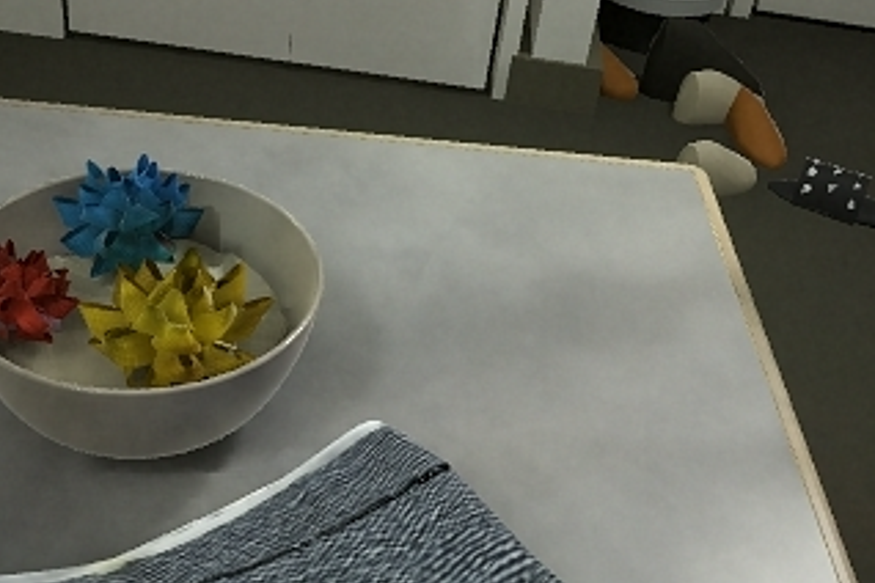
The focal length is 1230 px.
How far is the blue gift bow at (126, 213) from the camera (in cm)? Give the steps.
True size ≈ 5.2 cm
Edge pixels: (63, 222), (184, 205)
Apparent size = √((184 − 63)² + (222 − 205)²) = 122 px
Depth = focal length × true size / apparent size = 1230 × 5.2 / 122 = 52.4 cm
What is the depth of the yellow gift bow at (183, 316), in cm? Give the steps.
True size ≈ 7.4 cm
Edge pixels: (94, 334), (274, 299)
Apparent size = √((274 − 94)² + (334 − 299)²) = 183 px
Depth = focal length × true size / apparent size = 1230 × 7.4 / 183 = 49.7 cm
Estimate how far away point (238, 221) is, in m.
0.585
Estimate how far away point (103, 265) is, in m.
0.545
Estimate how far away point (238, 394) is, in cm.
49.3
